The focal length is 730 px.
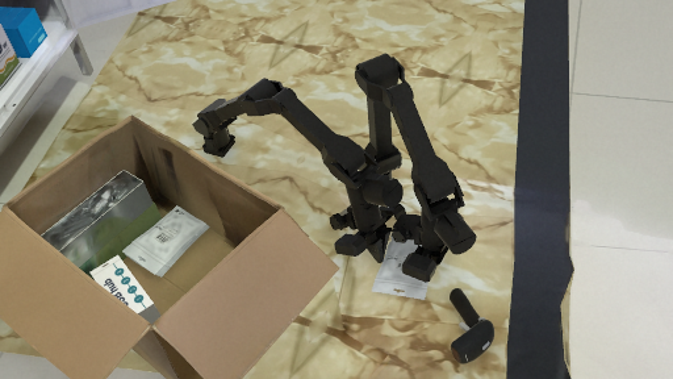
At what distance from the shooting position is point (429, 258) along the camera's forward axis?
1.472 m

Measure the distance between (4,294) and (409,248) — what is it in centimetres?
82.1

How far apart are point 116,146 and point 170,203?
8.60 inches

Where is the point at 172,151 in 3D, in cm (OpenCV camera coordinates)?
(-35.3, -8.1, 158.2)

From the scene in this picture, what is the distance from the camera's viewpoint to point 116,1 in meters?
2.094

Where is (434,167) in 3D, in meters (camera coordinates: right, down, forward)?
(0.184, -0.041, 1.380)

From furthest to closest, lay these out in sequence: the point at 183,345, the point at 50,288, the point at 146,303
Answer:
the point at 146,303
the point at 50,288
the point at 183,345

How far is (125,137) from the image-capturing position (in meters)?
1.628

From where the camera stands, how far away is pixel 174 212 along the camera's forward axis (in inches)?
67.19

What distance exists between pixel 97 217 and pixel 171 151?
0.208 m

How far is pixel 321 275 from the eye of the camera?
1.373m

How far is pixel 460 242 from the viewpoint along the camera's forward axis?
4.524 ft

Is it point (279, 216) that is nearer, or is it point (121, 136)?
point (279, 216)

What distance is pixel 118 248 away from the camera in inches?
64.63

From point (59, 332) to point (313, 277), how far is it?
1.501 ft

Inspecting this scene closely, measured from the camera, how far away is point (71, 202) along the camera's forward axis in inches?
62.24

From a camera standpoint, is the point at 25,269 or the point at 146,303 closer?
the point at 25,269
